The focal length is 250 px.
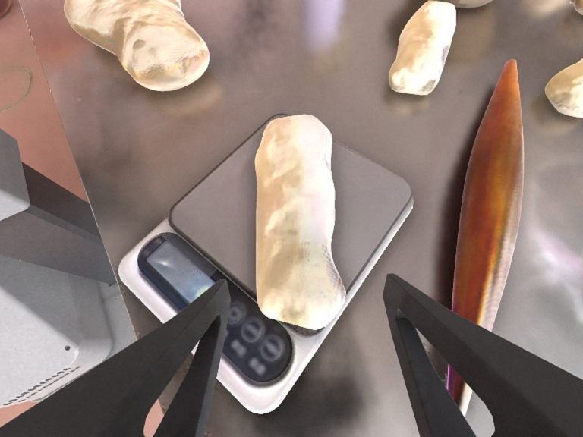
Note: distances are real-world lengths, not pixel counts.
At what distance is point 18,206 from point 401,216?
0.536 metres

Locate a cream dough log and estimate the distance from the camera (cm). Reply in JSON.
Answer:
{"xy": [295, 144], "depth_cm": 15.8}

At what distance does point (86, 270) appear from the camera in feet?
2.065

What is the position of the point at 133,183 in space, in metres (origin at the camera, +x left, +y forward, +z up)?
(0.134, 0.219, 0.030)

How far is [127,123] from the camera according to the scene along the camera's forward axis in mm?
248

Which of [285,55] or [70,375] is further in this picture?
[70,375]

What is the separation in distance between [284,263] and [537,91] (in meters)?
0.323

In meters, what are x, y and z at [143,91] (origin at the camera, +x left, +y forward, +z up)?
(0.152, 0.266, 0.132)

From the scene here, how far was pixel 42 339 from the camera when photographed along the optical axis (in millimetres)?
551

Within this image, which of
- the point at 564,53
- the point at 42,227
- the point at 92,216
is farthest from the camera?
the point at 92,216

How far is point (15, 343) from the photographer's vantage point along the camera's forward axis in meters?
0.540

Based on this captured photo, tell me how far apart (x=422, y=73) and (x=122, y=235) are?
29.6 centimetres

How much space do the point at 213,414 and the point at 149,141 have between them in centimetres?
22.3

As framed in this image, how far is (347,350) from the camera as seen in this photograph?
161mm

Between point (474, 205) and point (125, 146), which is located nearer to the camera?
point (474, 205)

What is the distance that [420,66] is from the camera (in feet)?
0.770

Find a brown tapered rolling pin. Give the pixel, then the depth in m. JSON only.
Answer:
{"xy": [495, 137], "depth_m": 0.190}

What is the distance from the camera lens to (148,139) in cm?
23.9

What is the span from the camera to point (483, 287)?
148 millimetres
